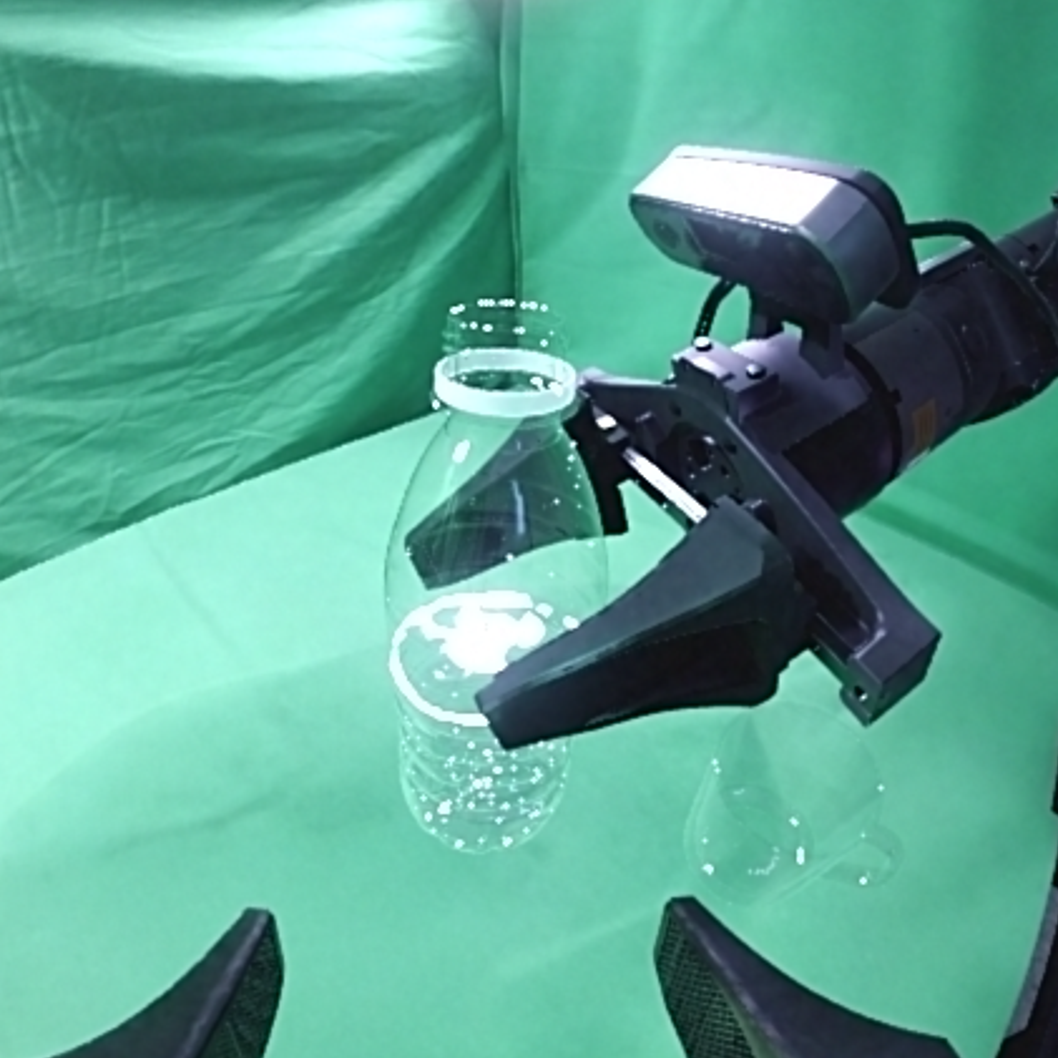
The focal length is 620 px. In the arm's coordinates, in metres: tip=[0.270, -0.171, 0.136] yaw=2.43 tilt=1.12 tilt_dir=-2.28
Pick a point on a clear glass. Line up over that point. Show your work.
Clear glass: pixel (810, 777)
Going straight down, the gripper lands at: (459, 1048)
Offset right in the picture ≈ 0.190 m
Offset up in the picture ≈ 0.109 m
Picture right, in the arm's axes = (cos(yaw), sin(yaw)) = (cos(2.43), sin(2.43)) = (-0.757, 0.653)
Picture up, in the arm's axes = (-sin(yaw), cos(yaw)) = (-0.653, -0.757)
Move = offset right * picture right + offset up * picture up = 0.190 * (-0.757, 0.653) + 0.109 * (-0.653, -0.757) = (-0.215, 0.042) m
New position = tip + move = (0.270, -0.171) + (-0.215, 0.042) = (0.055, -0.129) m
Distance to move = sqrt((-0.215)^2 + 0.042^2) = 0.219 m
Lined up before moving (within 0.02 m)? 0.219 >= 0.02, so no
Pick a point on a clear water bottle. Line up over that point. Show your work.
Clear water bottle: pixel (456, 521)
Going straight down, the gripper lands at: (459, 1048)
Offset right in the picture ≈ -0.005 m
Offset up in the picture ≈ 0.068 m
Picture right, in the arm's axes = (cos(yaw), sin(yaw)) = (cos(2.43), sin(2.43)) = (-0.757, 0.653)
Picture up, in the arm's axes = (-sin(yaw), cos(yaw)) = (-0.653, -0.757)
Move = offset right * picture right + offset up * picture up = -0.005 * (-0.757, 0.653) + 0.068 * (-0.653, -0.757) = (-0.041, -0.055) m
New position = tip + move = (0.270, -0.171) + (-0.041, -0.055) = (0.229, -0.226) m
Distance to move = sqrt((-0.041)^2 + (-0.055)^2) = 0.069 m
Lined up before moving (within 0.02 m)? 0.069 >= 0.02, so no
